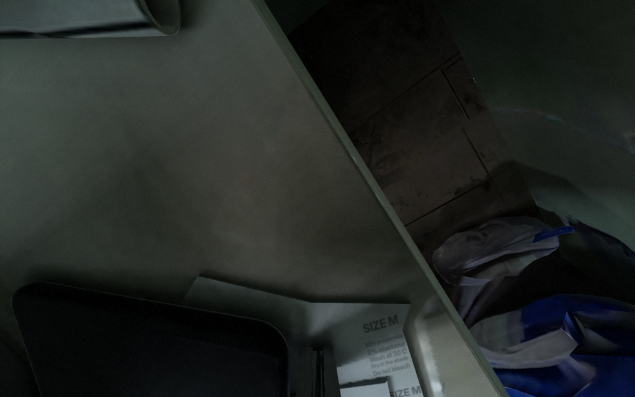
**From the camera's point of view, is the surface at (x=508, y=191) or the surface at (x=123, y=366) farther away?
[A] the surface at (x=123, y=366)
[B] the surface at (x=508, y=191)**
[B]

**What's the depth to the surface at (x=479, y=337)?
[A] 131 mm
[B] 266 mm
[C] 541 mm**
[C]

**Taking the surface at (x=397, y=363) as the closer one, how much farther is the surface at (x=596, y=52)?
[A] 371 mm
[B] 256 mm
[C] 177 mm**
[B]

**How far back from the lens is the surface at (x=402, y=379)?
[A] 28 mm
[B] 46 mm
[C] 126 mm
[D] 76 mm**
[C]

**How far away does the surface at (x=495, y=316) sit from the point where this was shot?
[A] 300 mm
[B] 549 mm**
[B]

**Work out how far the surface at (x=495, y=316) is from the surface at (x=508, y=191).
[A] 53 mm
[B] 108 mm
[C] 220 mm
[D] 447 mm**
[D]

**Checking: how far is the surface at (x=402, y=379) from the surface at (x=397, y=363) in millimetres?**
9 mm

